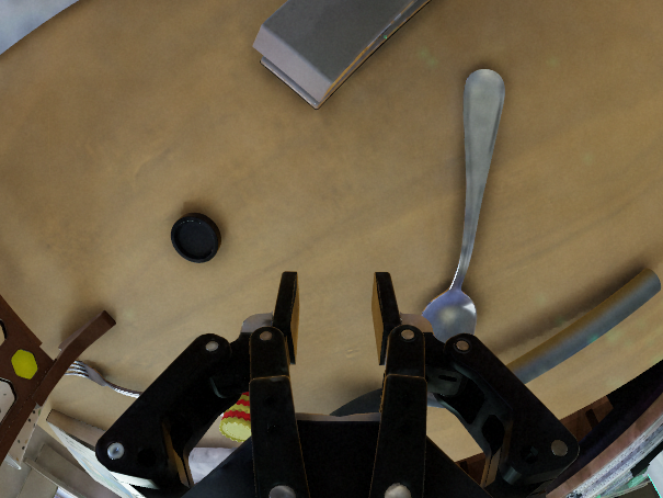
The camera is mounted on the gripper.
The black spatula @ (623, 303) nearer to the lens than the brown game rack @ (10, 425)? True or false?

False

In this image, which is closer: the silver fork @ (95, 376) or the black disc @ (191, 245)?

black disc

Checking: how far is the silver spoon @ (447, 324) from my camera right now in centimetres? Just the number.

22.0

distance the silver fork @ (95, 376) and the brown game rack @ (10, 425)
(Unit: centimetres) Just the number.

12.9

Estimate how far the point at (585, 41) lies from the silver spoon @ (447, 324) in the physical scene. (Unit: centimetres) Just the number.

19.9

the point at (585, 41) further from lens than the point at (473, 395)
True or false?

True

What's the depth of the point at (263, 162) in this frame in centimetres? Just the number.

17.6

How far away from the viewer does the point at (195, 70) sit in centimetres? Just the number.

15.1

